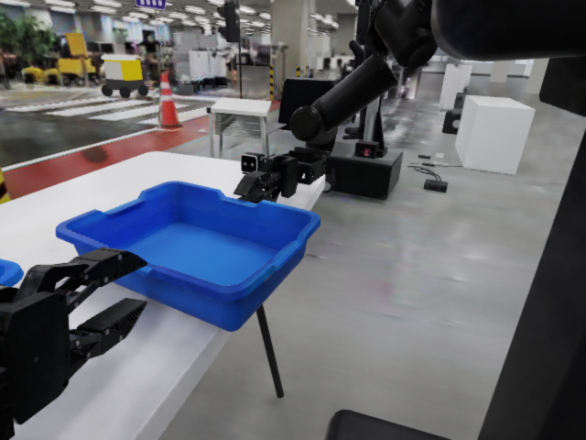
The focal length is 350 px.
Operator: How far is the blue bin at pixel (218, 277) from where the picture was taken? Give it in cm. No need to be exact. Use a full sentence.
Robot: The estimated depth of the blue bin at pixel (218, 277) from the camera is 52 cm.
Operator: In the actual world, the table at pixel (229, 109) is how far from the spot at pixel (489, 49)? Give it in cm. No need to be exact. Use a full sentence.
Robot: The real-world distance between the table at pixel (229, 109) and the spot at pixel (489, 49) is approximately 205 cm.
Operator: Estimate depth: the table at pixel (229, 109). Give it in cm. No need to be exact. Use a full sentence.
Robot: The z-distance from the camera to the table at pixel (229, 109) is 214 cm.
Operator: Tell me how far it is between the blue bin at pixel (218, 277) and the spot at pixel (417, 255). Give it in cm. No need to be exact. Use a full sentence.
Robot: The actual distance between the blue bin at pixel (218, 277) and the spot at pixel (417, 255) is close to 182 cm.
